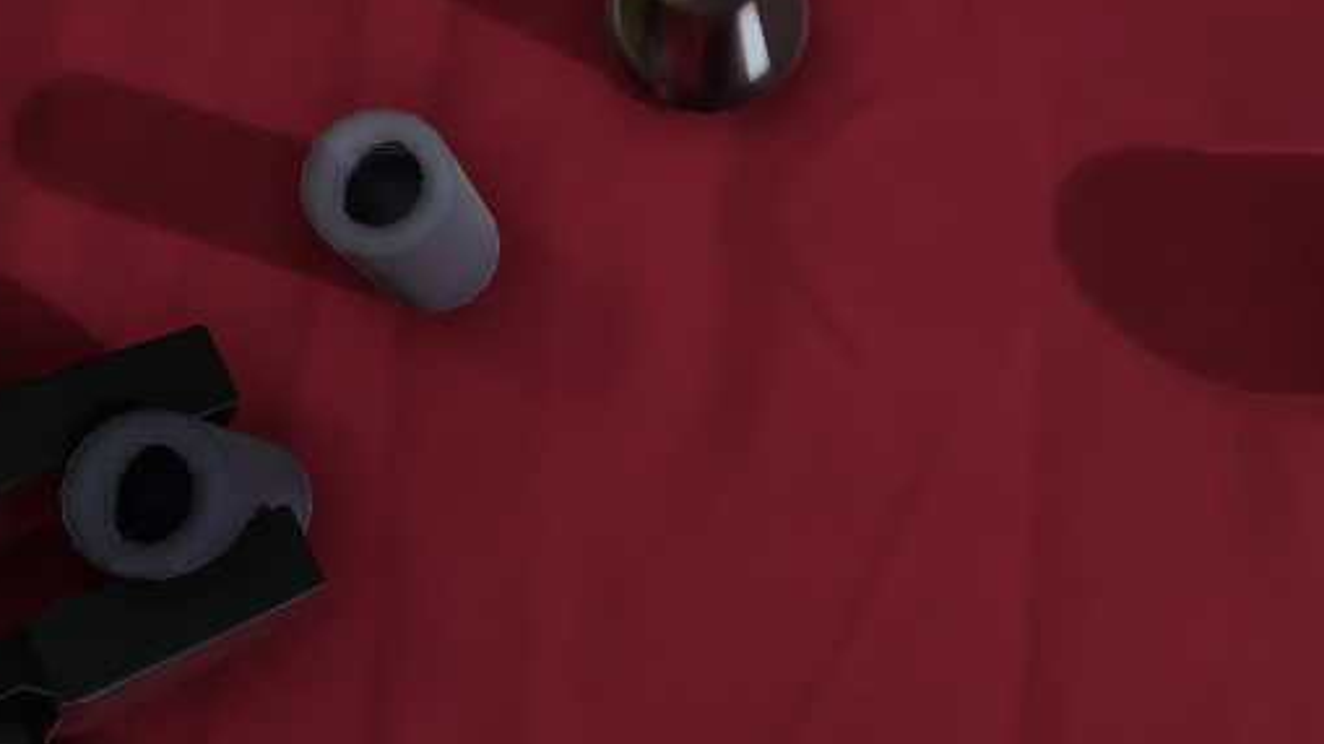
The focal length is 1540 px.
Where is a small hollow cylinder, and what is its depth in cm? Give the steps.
Pixel: (446, 238)
Opposite edges: (351, 262), (455, 158)
Size in pixels = √((455 − 351)² + (262 − 158)²) = 147 px
Actual size ≈ 1.2 cm
Distance = focal length × actual size / size in pixels = 1540 × 1.2 / 147 = 12.6 cm
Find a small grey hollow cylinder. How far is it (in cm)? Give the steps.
Pixel: (170, 482)
Opposite edges: (155, 408), (207, 564)
Size in pixels = √((207 − 155)² + (564 − 408)²) = 164 px
Actual size ≈ 1.3 cm
Distance = focal length × actual size / size in pixels = 1540 × 1.3 / 164 = 12.2 cm
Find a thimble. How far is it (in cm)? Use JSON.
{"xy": [688, 22], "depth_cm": 13.4}
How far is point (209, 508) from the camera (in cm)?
11.7
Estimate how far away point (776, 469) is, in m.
0.14
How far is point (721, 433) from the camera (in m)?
0.14
